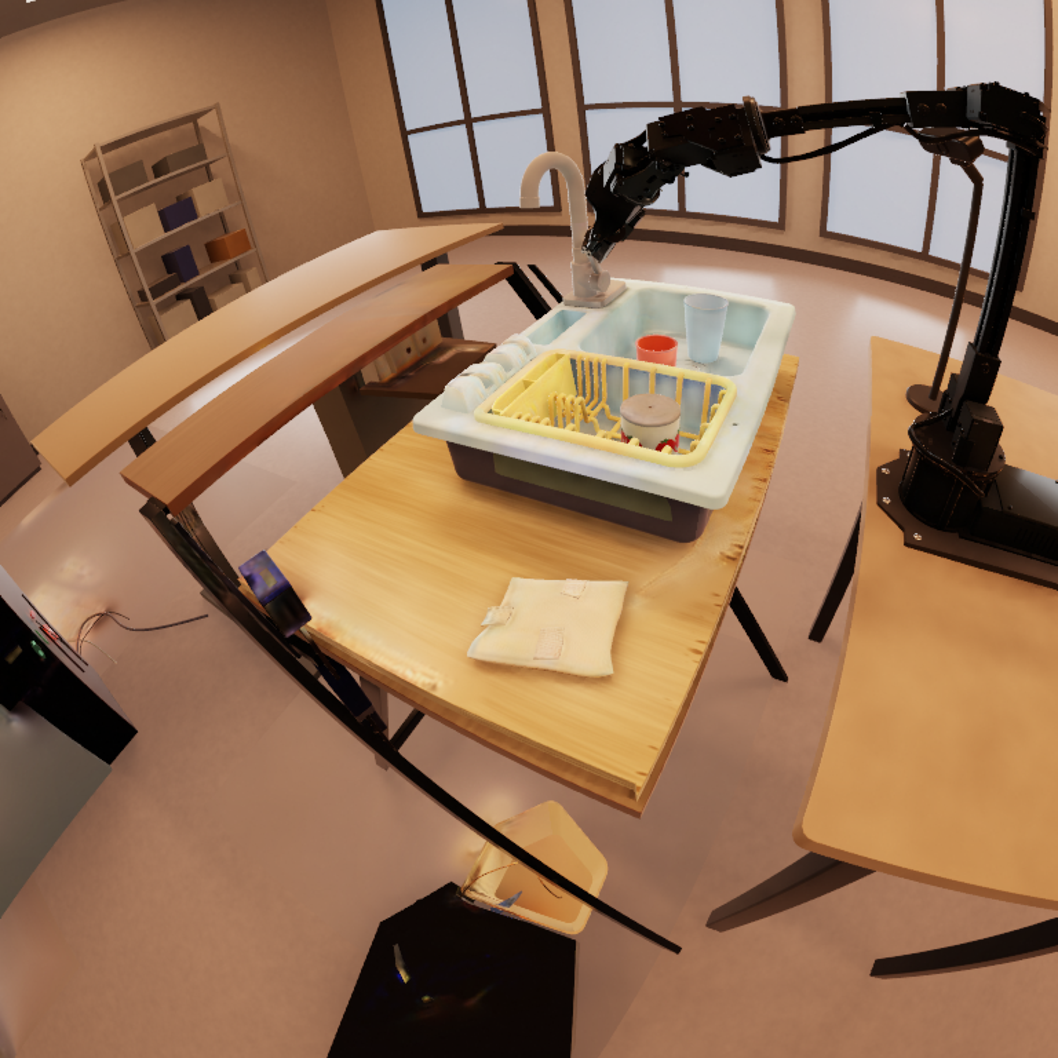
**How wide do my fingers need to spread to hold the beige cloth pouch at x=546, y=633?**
about 87 mm

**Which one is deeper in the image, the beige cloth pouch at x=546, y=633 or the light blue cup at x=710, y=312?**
the light blue cup

